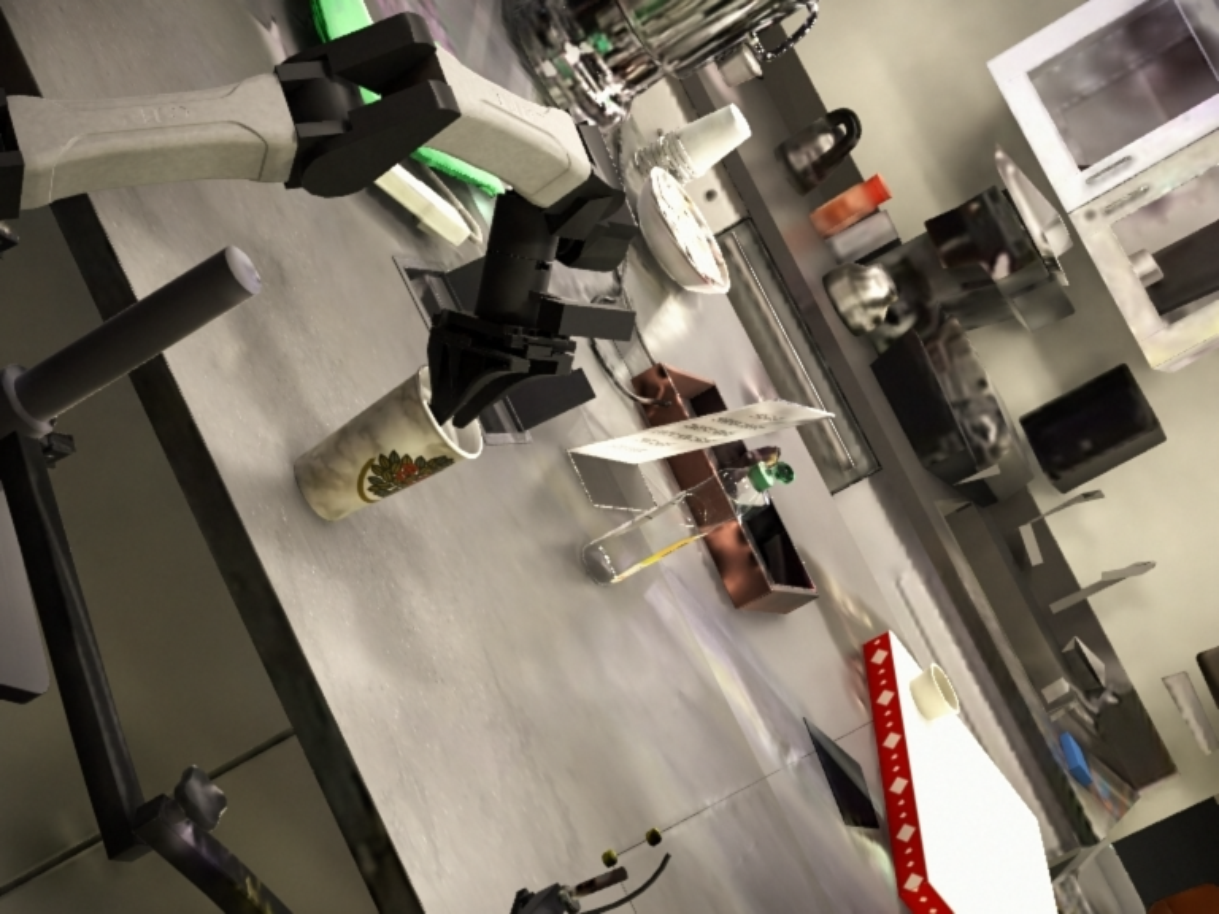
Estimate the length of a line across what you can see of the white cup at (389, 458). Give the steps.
Real span ≈ 7.5 cm
Edges: (357, 415), (409, 485)
Span in the image = √((409 - 357)² + (485 - 415)²) = 87 px
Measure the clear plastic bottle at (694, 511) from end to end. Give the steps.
Real span ≈ 24.3 cm
Edges: (587, 569), (786, 463)
Span in the image = √((786 - 587)² + (569 - 463)²) = 225 px
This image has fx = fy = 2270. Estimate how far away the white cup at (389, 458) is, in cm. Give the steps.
Distance = focal length × real span / span in the image = 2270 × 7.5 / 87 = 195.7 cm
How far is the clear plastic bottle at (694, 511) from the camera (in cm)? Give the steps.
Distance = focal length × real span / span in the image = 2270 × 24.3 / 225 = 245.2 cm
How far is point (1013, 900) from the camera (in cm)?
310.3
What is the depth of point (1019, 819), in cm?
334.7
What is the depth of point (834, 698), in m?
3.007
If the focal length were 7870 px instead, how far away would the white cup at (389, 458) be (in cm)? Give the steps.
Distance = focal length × real span / span in the image = 7870 × 7.5 / 87 = 678.4 cm
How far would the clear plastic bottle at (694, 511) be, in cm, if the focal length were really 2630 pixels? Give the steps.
Distance = focal length × real span / span in the image = 2630 × 24.3 / 225 = 284.0 cm
